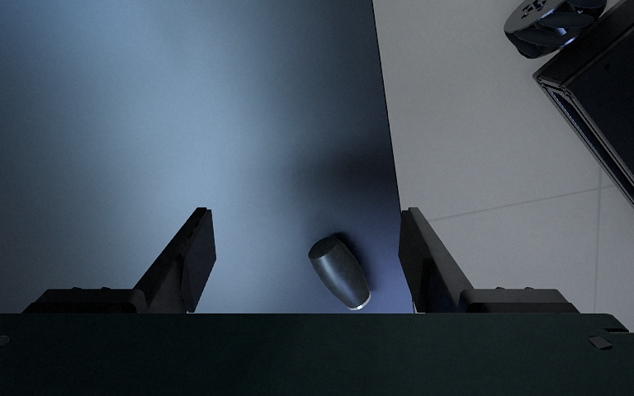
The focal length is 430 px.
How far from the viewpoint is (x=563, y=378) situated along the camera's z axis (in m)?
0.085

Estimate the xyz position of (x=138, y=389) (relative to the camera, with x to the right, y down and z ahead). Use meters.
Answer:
(-0.034, 0.036, 0.082)

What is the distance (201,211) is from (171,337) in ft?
0.296

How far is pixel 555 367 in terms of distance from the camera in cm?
8.7

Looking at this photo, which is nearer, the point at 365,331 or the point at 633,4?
the point at 365,331

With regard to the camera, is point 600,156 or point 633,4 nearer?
point 633,4

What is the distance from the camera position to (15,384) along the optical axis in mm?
83

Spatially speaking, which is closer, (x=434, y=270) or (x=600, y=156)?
(x=434, y=270)

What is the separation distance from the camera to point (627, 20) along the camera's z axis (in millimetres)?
687

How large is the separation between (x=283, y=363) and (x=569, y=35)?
87.7cm

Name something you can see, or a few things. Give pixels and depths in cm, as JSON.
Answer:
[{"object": "black barrel-shaped cylinder", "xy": [343, 275], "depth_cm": 27.0}]

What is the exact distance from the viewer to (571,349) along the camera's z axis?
92mm

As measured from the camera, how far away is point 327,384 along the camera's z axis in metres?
0.083

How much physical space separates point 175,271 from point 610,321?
0.123 m

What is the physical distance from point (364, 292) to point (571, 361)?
0.642 feet

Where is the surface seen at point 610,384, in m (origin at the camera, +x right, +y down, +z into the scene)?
(0.056, 0.036, 0.083)

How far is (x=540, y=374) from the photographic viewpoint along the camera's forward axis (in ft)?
0.281

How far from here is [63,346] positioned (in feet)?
0.305
